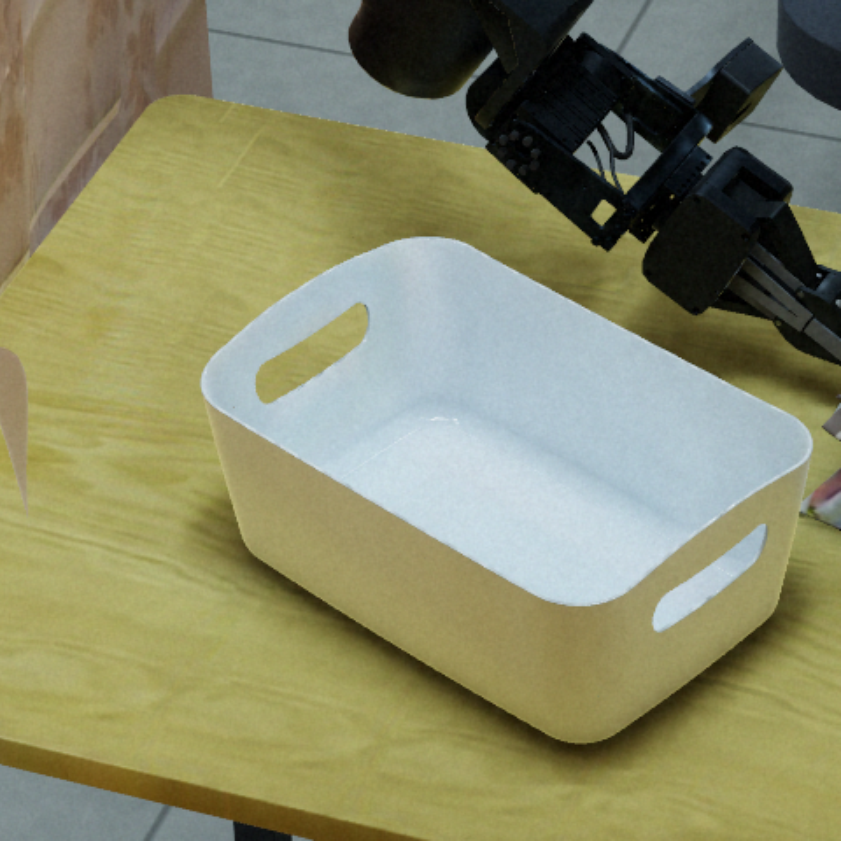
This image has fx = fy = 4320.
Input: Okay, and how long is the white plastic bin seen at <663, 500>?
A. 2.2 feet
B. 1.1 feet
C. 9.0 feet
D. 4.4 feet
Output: B. 1.1 feet
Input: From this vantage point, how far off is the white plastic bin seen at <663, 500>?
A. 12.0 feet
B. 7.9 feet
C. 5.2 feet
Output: B. 7.9 feet
